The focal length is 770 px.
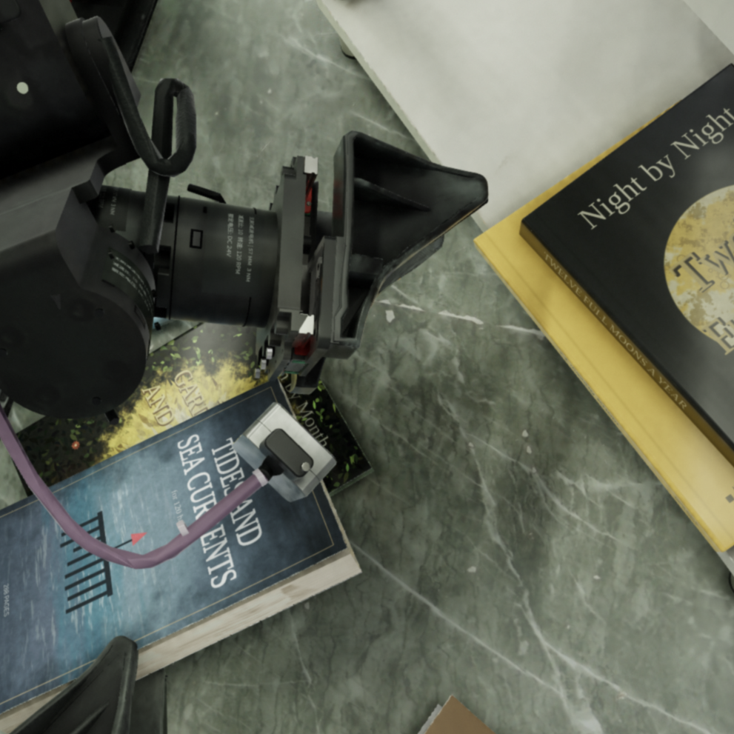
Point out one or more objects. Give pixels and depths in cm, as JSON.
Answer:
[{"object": "yellow book", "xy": [604, 371], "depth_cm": 43.0}]

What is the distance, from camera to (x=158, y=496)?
463 millimetres

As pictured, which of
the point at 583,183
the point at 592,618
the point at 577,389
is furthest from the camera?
the point at 577,389

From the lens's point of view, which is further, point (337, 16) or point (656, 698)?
point (337, 16)

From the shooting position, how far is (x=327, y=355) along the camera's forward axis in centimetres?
33.8

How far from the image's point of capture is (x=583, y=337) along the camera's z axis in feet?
1.433

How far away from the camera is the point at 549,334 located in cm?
44.0

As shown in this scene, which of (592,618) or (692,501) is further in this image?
(592,618)

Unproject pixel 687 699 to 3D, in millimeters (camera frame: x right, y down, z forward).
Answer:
(187, 195, 457)

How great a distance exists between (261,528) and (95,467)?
13.9 centimetres

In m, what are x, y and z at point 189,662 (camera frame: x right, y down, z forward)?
(-0.116, 0.193, 0.495)

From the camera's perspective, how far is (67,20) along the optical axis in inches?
12.30

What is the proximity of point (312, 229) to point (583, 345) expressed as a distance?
0.548 ft

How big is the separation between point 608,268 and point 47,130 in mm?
290

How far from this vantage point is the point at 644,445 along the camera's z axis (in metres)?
0.418

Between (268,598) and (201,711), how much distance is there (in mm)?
136

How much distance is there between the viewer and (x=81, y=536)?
31.8 cm

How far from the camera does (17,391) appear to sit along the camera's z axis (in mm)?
277
